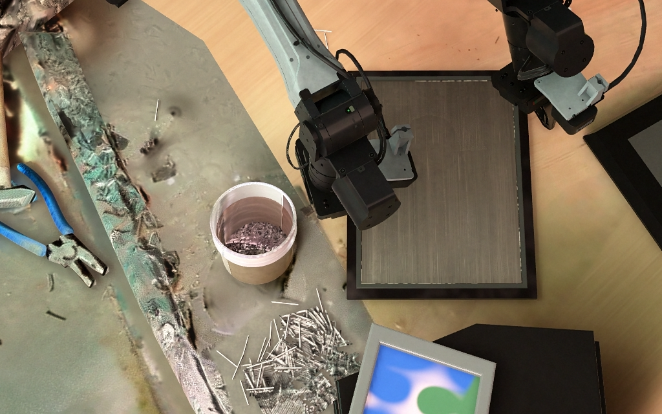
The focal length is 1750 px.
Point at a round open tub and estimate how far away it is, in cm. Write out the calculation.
Position in the image: (276, 261)
Edge pixels: (253, 181), (253, 283)
Apparent span = 283 - 181 = 102 px
True span ≈ 12.4 cm
Depth = focal length × true span / apparent span = 1750 × 12.4 / 102 = 212.7 cm
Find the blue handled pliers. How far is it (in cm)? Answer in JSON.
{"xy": [67, 249], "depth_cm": 214.8}
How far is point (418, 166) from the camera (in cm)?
217.0
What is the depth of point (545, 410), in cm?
193.8
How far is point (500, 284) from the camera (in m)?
2.088
